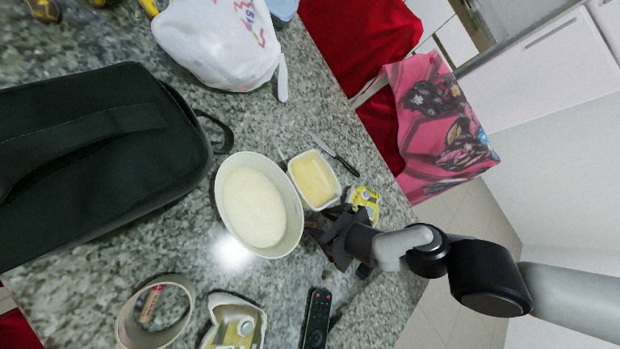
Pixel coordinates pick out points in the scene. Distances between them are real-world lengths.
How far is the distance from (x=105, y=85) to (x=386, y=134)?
71.2cm

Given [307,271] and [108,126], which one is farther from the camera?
[307,271]

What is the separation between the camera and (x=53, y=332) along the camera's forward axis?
236 millimetres

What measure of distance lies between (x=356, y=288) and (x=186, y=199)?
42.0 cm

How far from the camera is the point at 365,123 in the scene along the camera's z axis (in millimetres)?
723

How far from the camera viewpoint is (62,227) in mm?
182

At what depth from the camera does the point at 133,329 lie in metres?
0.26

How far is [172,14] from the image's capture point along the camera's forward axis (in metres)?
0.29

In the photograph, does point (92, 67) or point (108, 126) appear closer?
point (108, 126)

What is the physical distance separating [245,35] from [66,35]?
30.0cm

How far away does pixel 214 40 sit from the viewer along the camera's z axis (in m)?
0.31

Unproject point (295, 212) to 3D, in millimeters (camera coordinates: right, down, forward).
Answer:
(-25, 66, 323)

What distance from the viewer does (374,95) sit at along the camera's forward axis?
0.65 metres

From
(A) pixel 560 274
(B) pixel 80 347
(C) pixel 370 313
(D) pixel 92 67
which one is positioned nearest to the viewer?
(A) pixel 560 274

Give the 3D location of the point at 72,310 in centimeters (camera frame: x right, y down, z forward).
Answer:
(-32.1, 18.4, 24.7)

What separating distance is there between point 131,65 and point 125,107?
6.1 centimetres

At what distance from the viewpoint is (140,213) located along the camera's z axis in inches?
9.85
